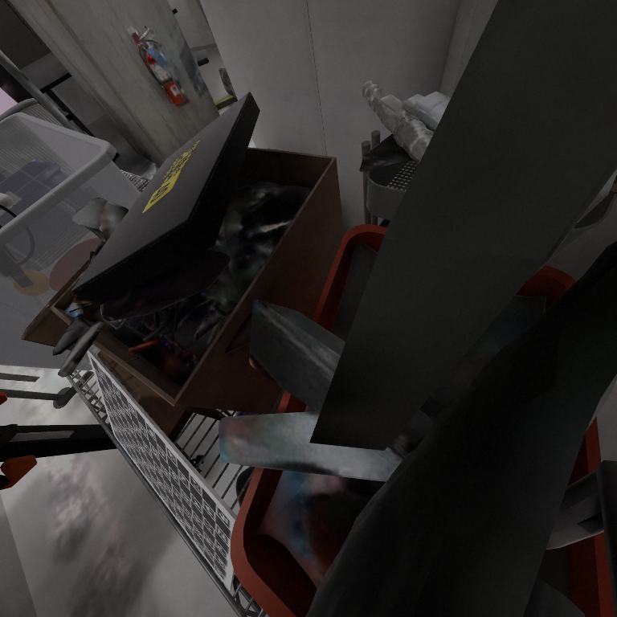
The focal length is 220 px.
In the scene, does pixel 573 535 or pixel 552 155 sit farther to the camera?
pixel 573 535

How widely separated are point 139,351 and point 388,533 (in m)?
0.246

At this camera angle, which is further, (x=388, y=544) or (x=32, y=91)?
(x=32, y=91)

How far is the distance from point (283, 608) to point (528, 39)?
0.238m

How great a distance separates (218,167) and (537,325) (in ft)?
0.647

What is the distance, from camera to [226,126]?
8.49 inches

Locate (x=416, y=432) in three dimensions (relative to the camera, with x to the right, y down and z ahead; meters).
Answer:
(0.054, 0.062, 0.112)

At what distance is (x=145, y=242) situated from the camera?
14.2 centimetres

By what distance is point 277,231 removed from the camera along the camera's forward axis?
0.981ft

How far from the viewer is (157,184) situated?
240mm

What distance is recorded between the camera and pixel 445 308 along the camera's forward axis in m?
0.060

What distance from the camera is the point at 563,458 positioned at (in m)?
0.041

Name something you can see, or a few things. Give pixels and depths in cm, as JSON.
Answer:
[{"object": "black box", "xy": [177, 225], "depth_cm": 12.7}, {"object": "checkered calibration board", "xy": [190, 500], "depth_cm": 24.0}]

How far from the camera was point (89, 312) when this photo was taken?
0.299 metres

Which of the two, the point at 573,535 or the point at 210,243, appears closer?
the point at 573,535

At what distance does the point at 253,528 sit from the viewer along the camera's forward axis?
0.501ft

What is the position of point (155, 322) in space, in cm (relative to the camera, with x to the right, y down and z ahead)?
(-15.4, 1.4, 22.6)
